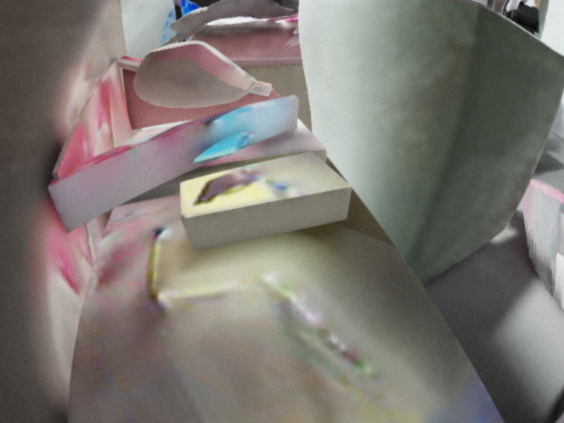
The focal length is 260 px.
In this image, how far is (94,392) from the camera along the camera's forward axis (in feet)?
0.221

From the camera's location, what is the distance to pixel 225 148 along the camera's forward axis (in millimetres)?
145

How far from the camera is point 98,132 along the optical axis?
0.145 metres

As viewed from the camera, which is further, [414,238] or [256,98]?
[256,98]

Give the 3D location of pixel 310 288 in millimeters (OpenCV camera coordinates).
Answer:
(12, 32, 108)

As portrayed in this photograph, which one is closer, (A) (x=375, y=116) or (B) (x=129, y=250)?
(B) (x=129, y=250)

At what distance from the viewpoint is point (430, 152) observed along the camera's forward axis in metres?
0.146

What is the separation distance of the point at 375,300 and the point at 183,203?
3.75 inches

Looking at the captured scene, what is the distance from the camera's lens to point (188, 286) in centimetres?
11.0

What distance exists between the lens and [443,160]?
13.9 centimetres

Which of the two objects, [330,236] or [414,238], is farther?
[414,238]

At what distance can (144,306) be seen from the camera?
0.331 ft

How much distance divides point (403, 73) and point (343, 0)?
7.7 centimetres

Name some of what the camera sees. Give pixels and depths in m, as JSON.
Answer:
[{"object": "pink white packet", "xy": [549, 237], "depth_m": 0.223}, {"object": "grey cloth", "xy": [249, 2], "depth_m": 0.256}, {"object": "small yellow-topped box", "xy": [294, 186], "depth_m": 0.123}]

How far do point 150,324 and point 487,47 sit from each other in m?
0.214

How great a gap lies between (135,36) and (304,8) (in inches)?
30.45

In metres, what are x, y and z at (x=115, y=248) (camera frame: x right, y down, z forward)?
(-0.093, 0.021, 0.127)

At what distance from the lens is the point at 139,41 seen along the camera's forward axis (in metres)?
0.652
